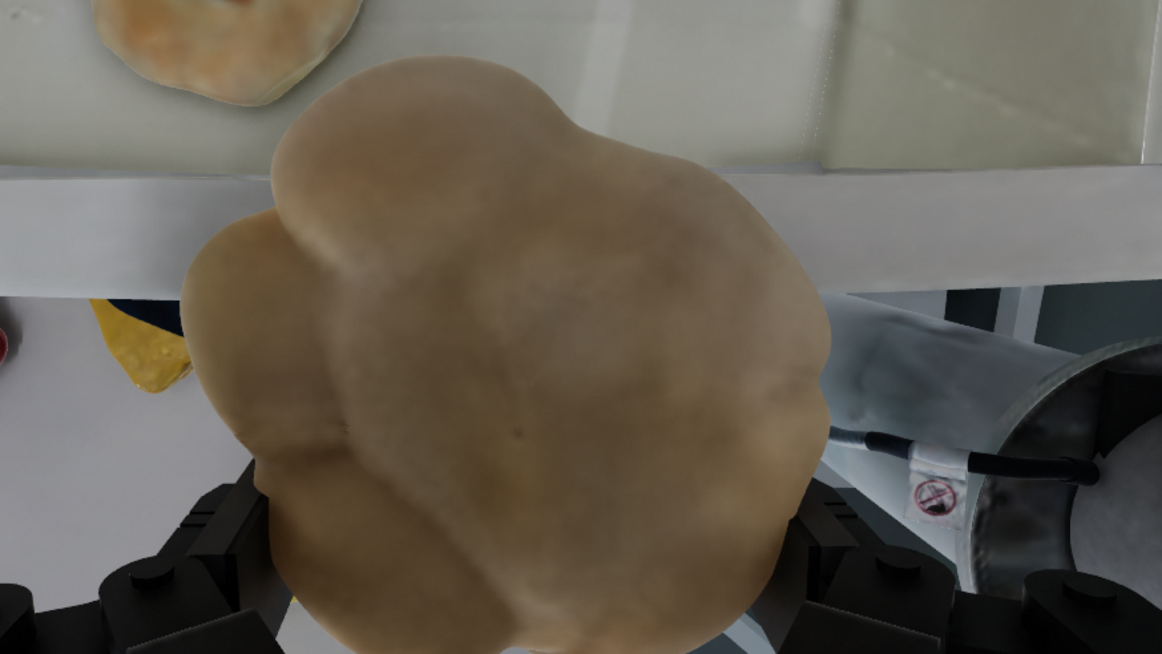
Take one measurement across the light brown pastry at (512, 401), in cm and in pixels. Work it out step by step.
Real size ≈ 8.8 cm
Edges: (203, 244), (784, 539)
Apparent size = sqrt((784 - 203)^2 + (539 - 244)^2) = 652 px
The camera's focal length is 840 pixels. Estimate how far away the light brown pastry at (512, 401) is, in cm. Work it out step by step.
Depth = focal length * real size / apparent size = 840 * 8.8 / 652 = 11.3 cm
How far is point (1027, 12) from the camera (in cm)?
20.2
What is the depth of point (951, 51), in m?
0.231
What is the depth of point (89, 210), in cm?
17.4
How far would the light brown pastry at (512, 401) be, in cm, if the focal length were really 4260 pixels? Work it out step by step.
Depth = focal length * real size / apparent size = 4260 * 8.8 / 652 = 57.5 cm
